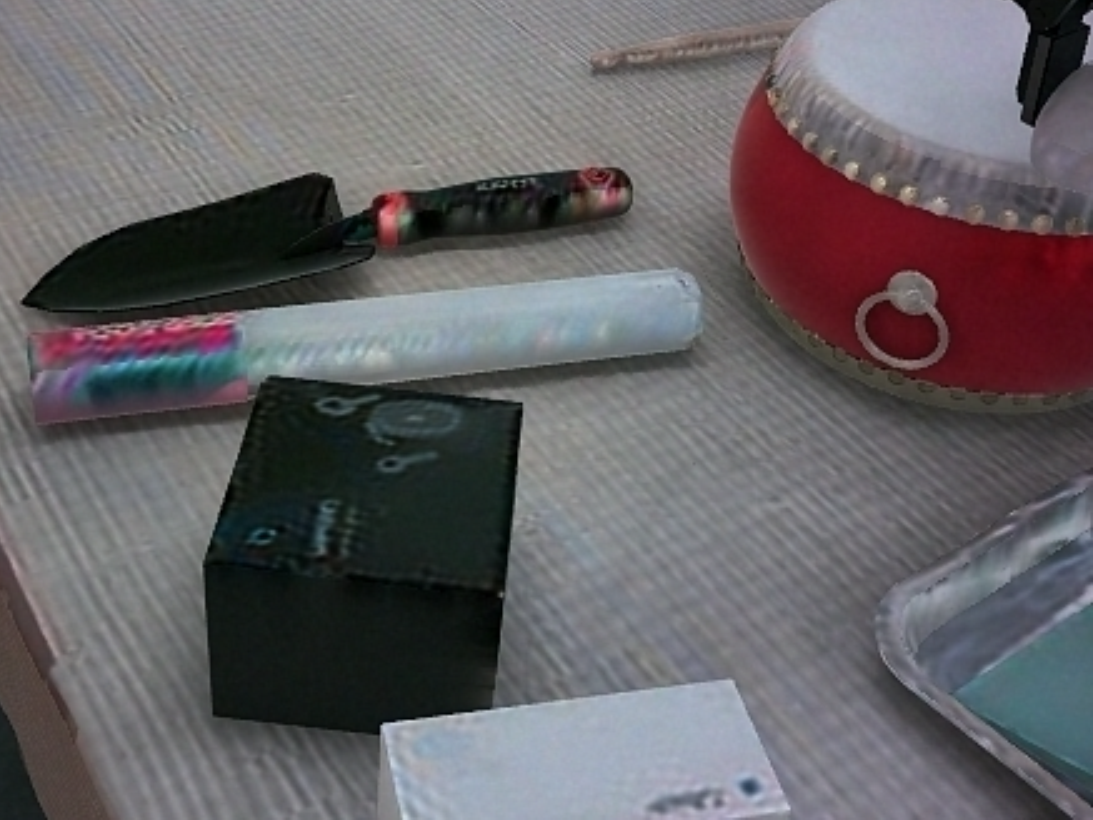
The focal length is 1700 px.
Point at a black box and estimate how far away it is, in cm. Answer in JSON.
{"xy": [361, 636], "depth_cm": 59.1}
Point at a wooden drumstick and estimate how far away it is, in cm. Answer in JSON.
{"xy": [709, 48], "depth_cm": 106.9}
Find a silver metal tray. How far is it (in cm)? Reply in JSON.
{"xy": [1051, 571], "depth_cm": 71.0}
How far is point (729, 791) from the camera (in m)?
0.531
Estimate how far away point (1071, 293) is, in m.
0.728
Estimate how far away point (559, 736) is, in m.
0.546
